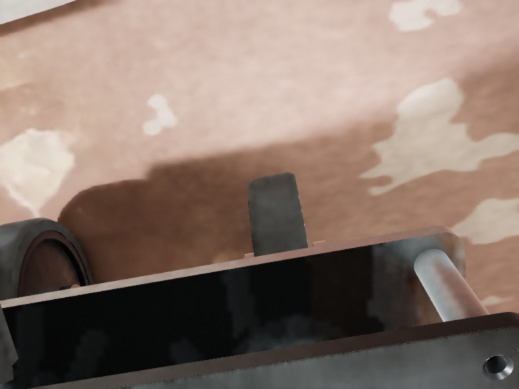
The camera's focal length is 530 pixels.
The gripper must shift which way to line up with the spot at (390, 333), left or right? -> Right
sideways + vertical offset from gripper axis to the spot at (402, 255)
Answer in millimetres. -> 82mm to the right, 107mm down
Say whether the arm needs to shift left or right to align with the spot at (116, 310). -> Left
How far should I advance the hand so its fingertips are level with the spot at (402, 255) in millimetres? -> ~209mm
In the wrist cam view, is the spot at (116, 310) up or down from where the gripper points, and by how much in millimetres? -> 143mm down
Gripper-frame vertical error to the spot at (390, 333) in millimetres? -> 100mm down
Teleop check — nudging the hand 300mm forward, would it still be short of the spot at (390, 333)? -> No
